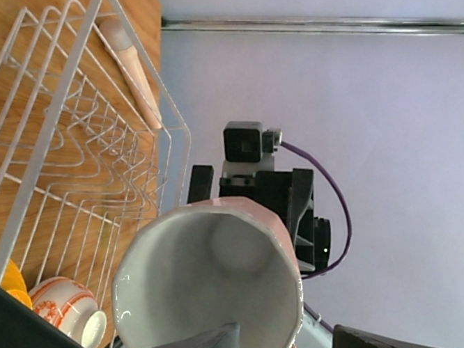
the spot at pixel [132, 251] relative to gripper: Left: 6.6 cm, up: 0.7 cm and forward: 3.1 cm
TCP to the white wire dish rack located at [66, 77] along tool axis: 19.4 cm
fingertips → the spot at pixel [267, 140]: 24.6 cm
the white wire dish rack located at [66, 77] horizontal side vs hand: Left
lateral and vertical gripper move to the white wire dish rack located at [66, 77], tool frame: Left: 18.5 cm and up: 7.4 cm
